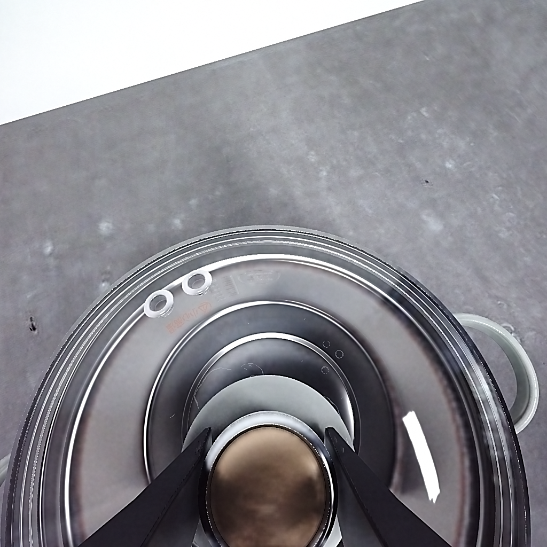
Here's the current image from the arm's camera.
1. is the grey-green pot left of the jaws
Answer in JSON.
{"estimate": false}
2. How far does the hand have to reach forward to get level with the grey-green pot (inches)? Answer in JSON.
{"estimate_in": 2.0}
